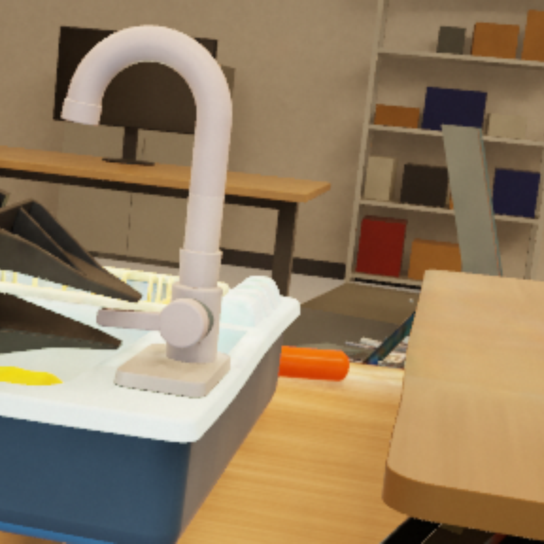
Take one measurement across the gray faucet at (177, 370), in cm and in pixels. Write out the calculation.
Actual span ≈ 5.6 cm
Edge pixels: (122, 363), (224, 377)
Apparent span = √((224 − 122)² + (377 − 363)²) = 103 px
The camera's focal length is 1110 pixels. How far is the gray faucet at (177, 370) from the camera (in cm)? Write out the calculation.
Depth = focal length × actual span / apparent span = 1110 × 5.6 / 103 = 60.3 cm
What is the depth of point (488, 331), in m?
0.76
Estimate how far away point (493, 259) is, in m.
1.31
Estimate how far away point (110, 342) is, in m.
0.59
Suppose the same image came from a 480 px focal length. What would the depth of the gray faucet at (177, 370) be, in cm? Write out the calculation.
Depth = focal length × actual span / apparent span = 480 × 5.6 / 103 = 26.1 cm
